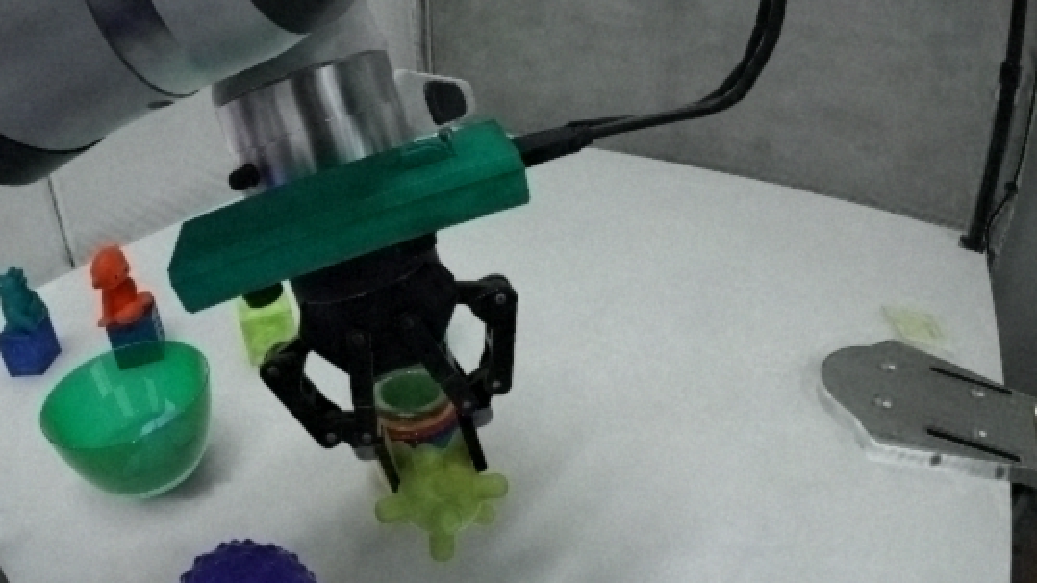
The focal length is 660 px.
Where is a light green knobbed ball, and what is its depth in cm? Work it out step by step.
Pixel: (451, 503)
Endpoints: (392, 445), (467, 526)
Span in pixels = sqrt((467 - 392)**2 + (526 - 445)**2) = 110 px
Actual span ~ 6.2 cm
Depth = focal length * actual span / span in pixels = 660 * 6.2 / 110 = 37.2 cm
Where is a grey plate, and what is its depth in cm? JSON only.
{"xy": [935, 431], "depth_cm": 50.3}
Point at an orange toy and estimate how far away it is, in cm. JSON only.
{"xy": [118, 287], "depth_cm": 61.1}
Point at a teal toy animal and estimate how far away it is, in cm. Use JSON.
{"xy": [14, 310], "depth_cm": 58.2}
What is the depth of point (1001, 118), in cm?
78.1
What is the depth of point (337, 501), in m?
0.48
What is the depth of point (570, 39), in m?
1.23
